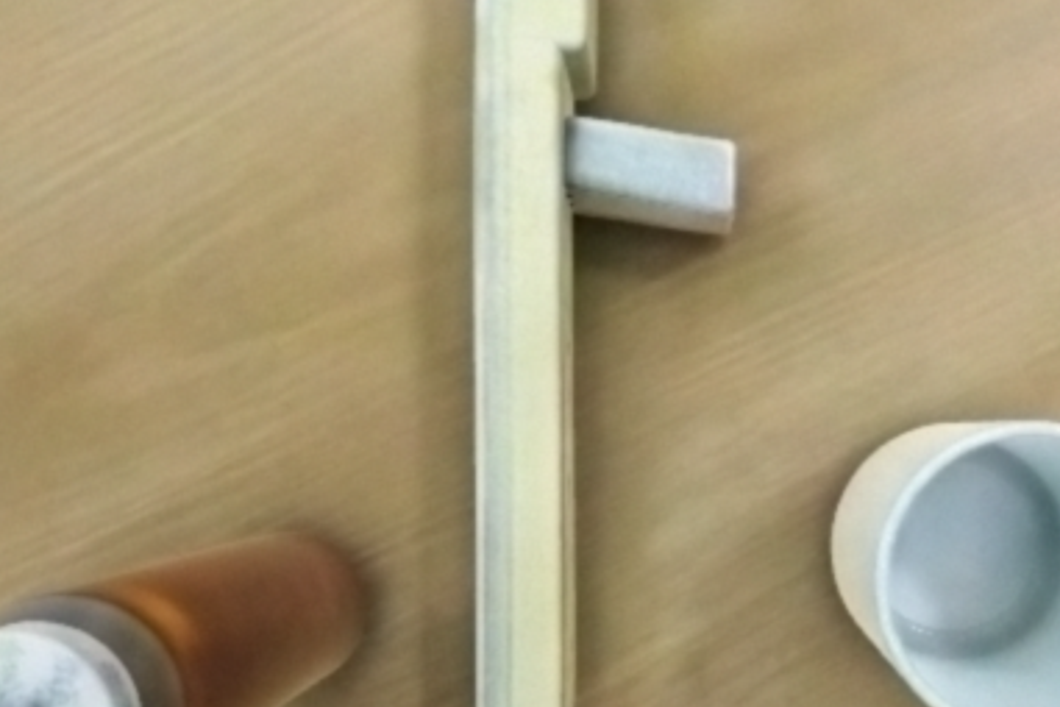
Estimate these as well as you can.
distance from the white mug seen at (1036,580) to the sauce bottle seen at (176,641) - 24.7 cm
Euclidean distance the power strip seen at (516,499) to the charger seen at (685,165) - 10.5 cm
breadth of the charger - 4.9 cm
